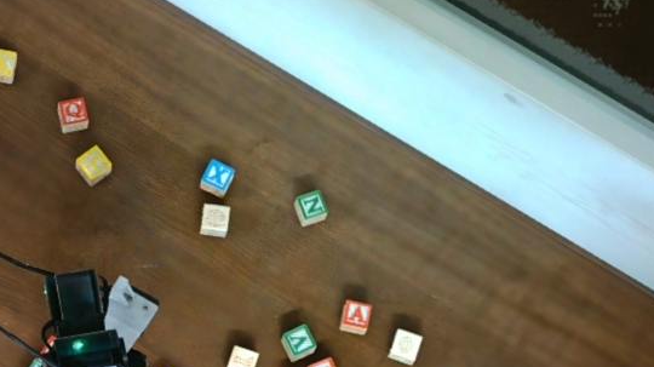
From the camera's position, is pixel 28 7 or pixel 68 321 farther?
pixel 28 7

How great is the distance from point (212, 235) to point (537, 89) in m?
0.49

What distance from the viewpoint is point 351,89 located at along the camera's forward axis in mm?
3632

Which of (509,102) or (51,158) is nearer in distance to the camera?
(509,102)

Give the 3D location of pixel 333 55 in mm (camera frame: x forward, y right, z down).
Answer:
(3563, 8, -147)

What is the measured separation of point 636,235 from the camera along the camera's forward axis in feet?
11.62

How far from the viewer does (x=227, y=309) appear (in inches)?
142.50

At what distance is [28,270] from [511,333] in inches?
22.40

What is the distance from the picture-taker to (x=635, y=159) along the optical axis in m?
3.33

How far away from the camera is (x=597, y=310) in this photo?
3663 mm

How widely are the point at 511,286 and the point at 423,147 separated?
0.639 feet

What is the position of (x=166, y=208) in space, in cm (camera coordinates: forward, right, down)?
(364.4, -18.8, 3.0)

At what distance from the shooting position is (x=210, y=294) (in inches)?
142.60

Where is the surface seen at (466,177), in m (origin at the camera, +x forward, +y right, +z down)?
(3.686, 0.166, -0.007)

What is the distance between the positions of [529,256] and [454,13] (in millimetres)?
444

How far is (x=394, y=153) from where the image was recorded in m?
3.69

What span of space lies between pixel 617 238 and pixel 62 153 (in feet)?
2.15

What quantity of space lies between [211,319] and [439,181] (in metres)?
0.32

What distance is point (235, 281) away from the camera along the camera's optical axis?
11.907 ft

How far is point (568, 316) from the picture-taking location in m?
3.66

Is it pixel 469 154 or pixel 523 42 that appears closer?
pixel 523 42
